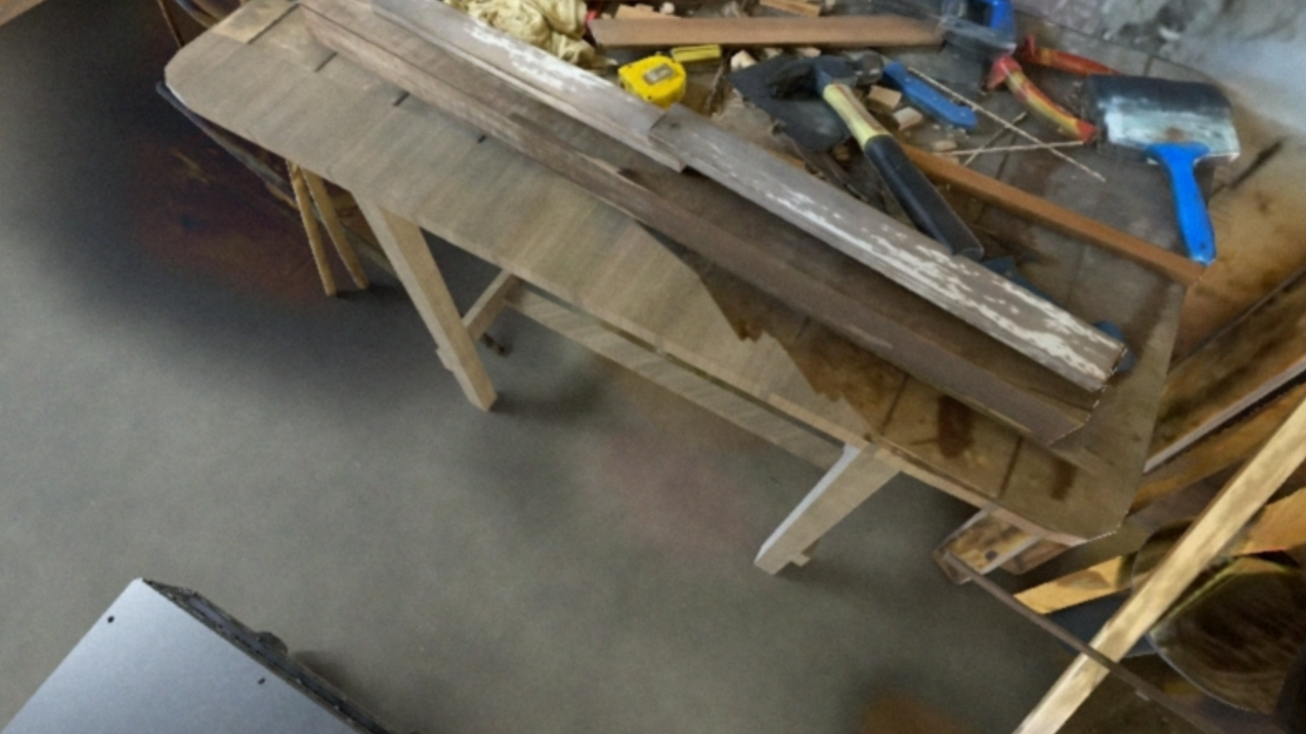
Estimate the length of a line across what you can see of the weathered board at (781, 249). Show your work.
Physical size ≈ 82.9 cm
Edge pixels: (309, 22), (1097, 401)
Size in the image = sqrt((1097 - 309)^2 + (401 - 22)^2) = 874 px
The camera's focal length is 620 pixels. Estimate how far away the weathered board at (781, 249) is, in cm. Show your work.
Distance = focal length * physical size / size in the image = 620 * 82.9 / 874 = 58.8 cm
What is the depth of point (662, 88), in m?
0.631
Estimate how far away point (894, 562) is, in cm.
129.2
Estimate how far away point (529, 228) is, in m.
0.582
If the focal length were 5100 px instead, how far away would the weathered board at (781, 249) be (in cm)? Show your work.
Distance = focal length * physical size / size in the image = 5100 * 82.9 / 874 = 483.7 cm
